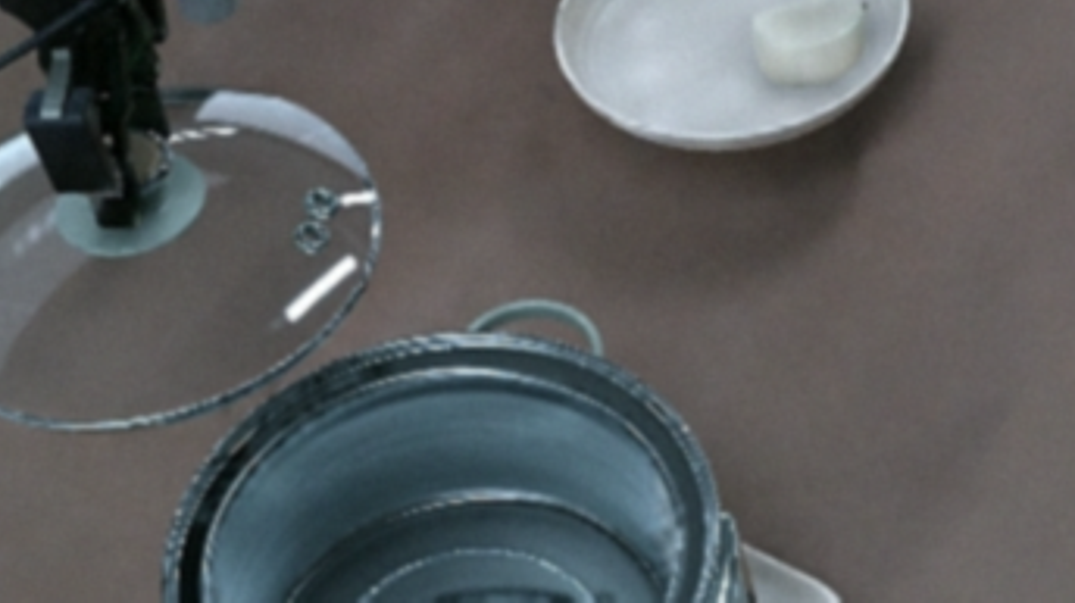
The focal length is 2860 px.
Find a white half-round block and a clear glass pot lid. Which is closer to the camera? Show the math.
White half-round block: pixel (835, 20), depth ≈ 156.1 cm
Clear glass pot lid: pixel (17, 285), depth ≈ 130.2 cm
Depths: 130.2 < 156.1
Answer: clear glass pot lid
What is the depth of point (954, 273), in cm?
152.5
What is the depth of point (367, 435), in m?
1.329
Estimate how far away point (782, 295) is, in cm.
152.9
